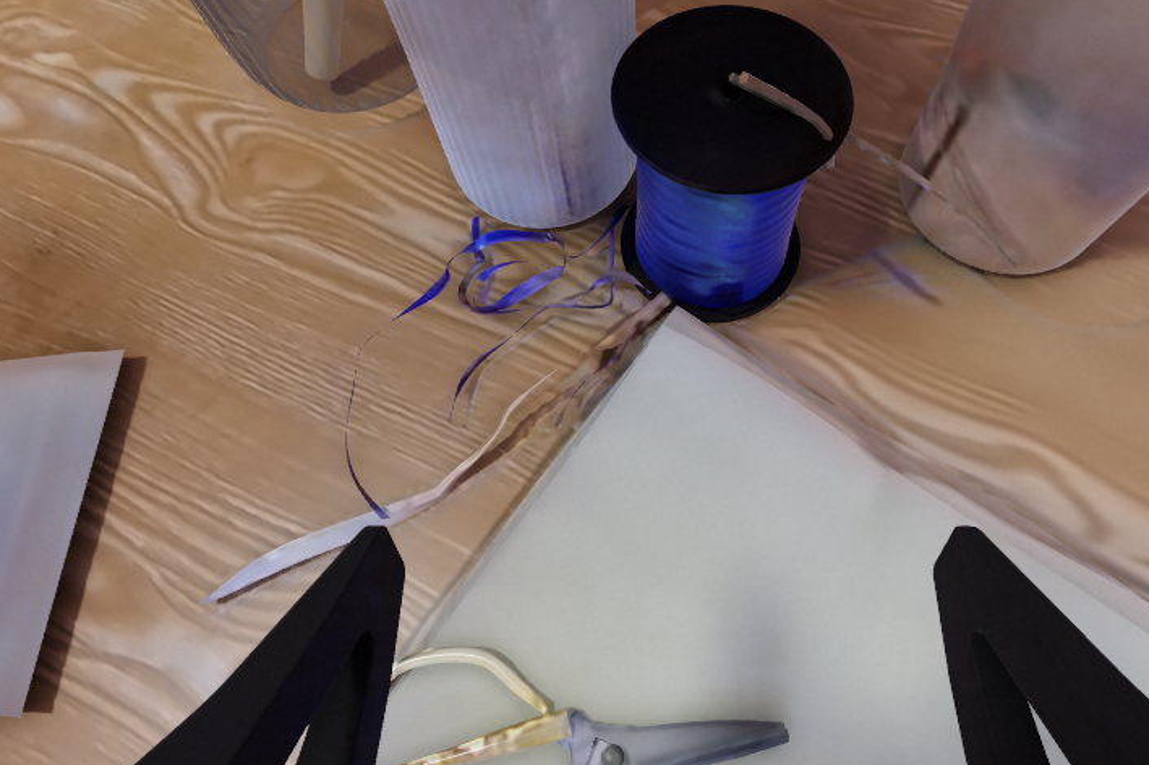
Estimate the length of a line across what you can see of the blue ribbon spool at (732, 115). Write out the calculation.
True size ≈ 13.1 cm
Edges: (732, 4), (732, 320)
Size in the image = 320 - 4 = 316 px
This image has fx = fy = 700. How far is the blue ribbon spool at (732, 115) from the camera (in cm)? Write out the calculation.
Distance = focal length × true size / size in the image = 700 × 13.1 / 316 = 29.0 cm
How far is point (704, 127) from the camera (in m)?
0.25
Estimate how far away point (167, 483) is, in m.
0.30
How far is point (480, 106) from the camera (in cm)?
27.2
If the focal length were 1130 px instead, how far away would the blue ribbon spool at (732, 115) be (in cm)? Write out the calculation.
Distance = focal length × true size / size in the image = 1130 × 13.1 / 316 = 46.8 cm
